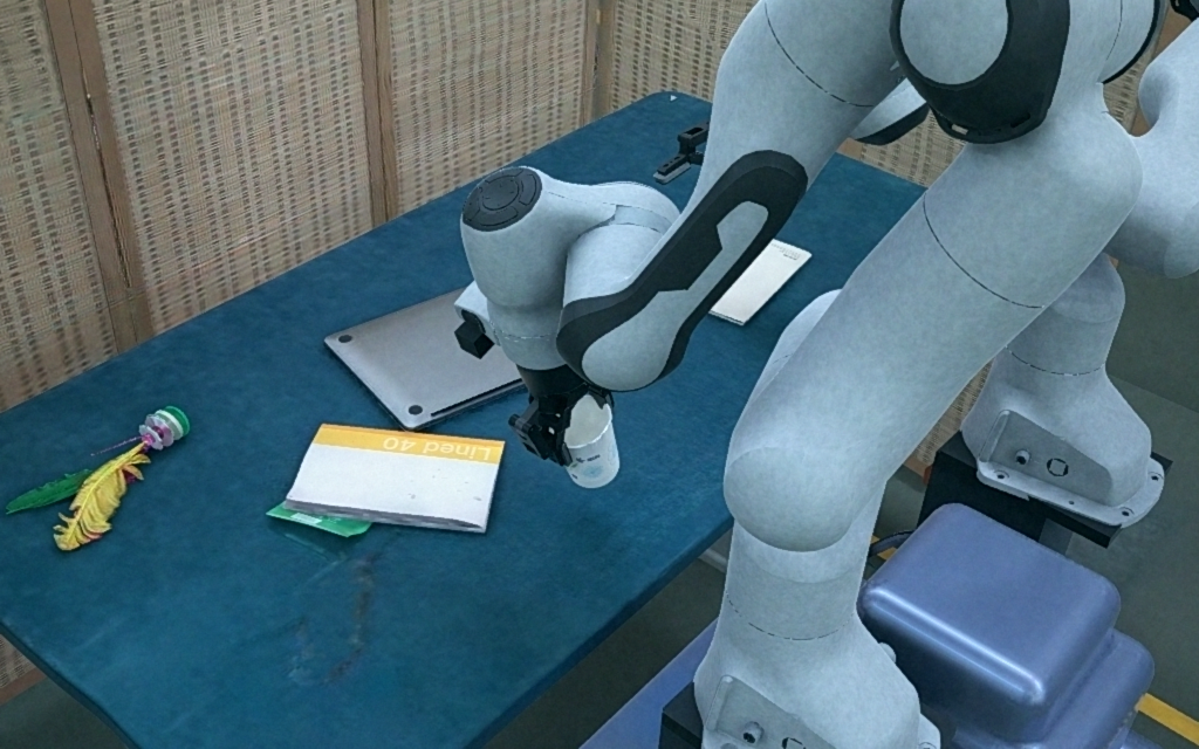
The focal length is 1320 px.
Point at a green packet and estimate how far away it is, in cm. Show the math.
Pixel: (327, 524)
Edges: (271, 509), (365, 530)
Apparent span = √((365 − 271)² + (530 − 509)²) = 96 px
Actual span ≈ 10.0 cm
Distance = focal length × actual span / apparent span = 1320 × 10.0 / 96 = 137.5 cm
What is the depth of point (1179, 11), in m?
1.456
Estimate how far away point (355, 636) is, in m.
1.244
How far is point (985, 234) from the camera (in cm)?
81.1
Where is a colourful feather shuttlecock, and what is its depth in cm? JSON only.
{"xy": [164, 425], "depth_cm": 142.4}
